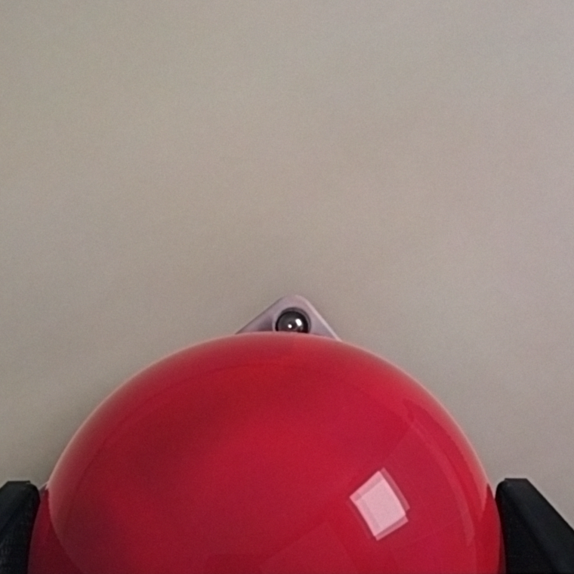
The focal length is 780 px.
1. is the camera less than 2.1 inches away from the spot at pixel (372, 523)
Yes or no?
No
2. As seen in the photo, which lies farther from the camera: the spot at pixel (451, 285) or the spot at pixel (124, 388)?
It's the spot at pixel (451, 285).
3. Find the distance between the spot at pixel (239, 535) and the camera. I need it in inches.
Its depth is about 4.6 inches.
